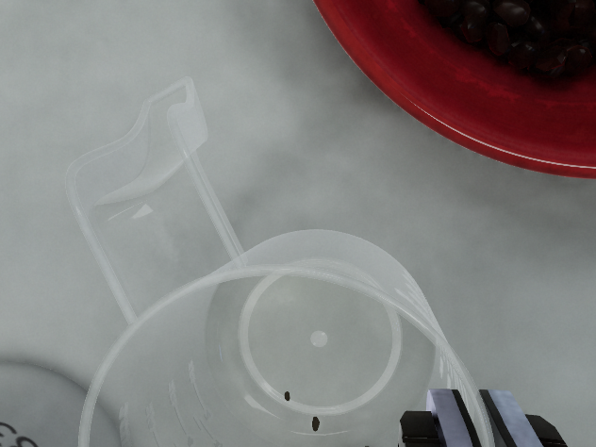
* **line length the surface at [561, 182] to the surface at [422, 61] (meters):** 0.068
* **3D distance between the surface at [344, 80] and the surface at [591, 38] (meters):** 0.073
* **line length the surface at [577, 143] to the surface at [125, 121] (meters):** 0.141
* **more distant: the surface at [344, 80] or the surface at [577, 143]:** surface at [344, 80]
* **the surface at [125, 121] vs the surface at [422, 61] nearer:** surface at [422, 61]
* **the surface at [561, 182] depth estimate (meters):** 0.232
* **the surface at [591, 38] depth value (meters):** 0.207
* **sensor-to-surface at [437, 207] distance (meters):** 0.238
